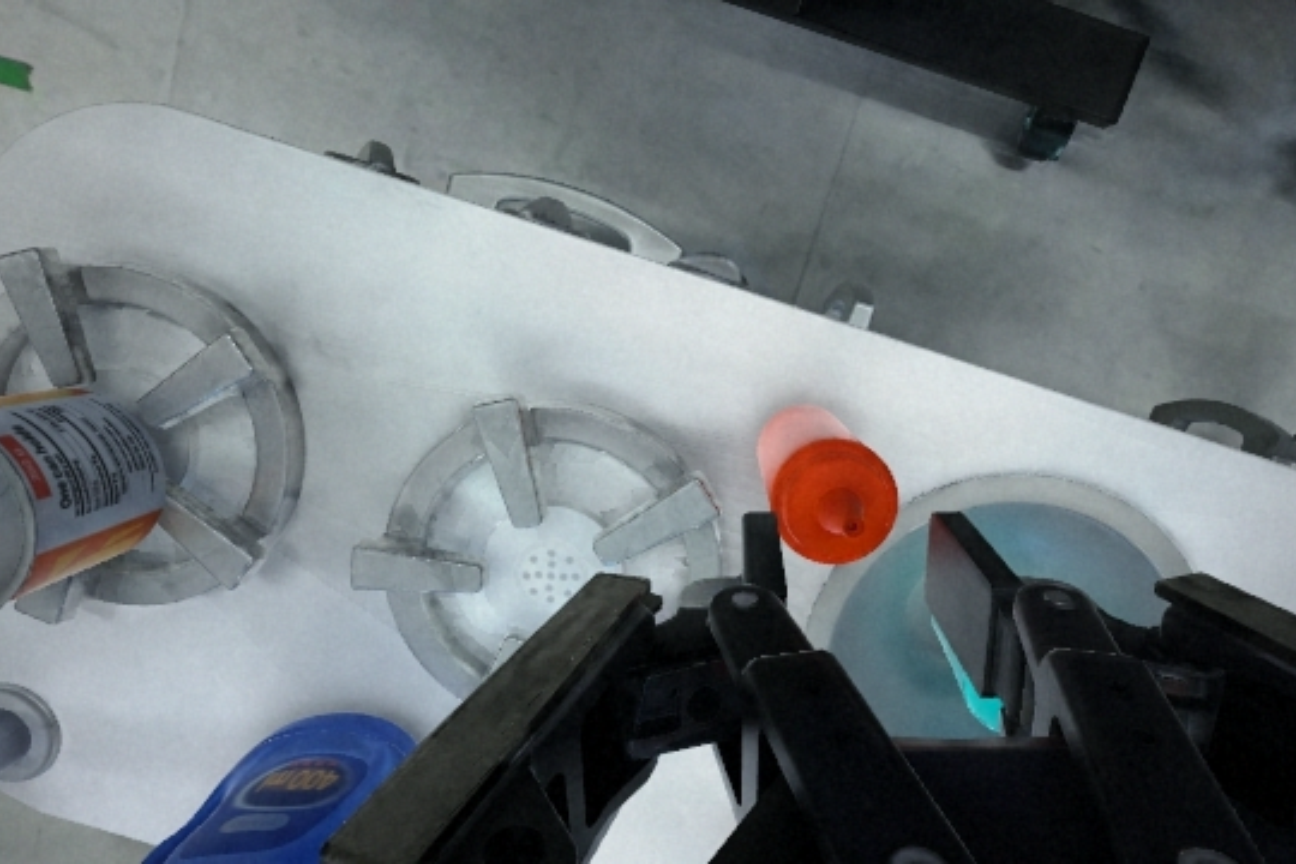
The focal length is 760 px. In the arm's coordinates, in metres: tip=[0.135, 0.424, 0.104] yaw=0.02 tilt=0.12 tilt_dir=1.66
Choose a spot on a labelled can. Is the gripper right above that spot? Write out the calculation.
Labelled can: at (92, 493)
Where the gripper would land: (835, 524)
Gap right in the picture ≈ -0.228 m
Gap up in the picture ≈ -0.004 m
Picture right, in the arm's axes = (cos(yaw), sin(yaw)) = (cos(0.02), sin(0.02)) = (1.000, 0.020)
Picture up, in the arm's axes = (-sin(yaw), cos(yaw)) = (-0.020, 1.000)
Move = gap right × picture right + gap up × picture up = -0.228 × (1.000, 0.020) + (-0.004) × (-0.020, 1.000) = (-0.228, -0.009) m
Target = tip + move = (0.135, 0.424) + (-0.228, -0.009) = (-0.093, 0.415) m
Length of the move = √((-0.228)² + (-0.009)²) = 0.228 m
Lined up (within 0.02 m)? 0.228 ≥ 0.02, so no
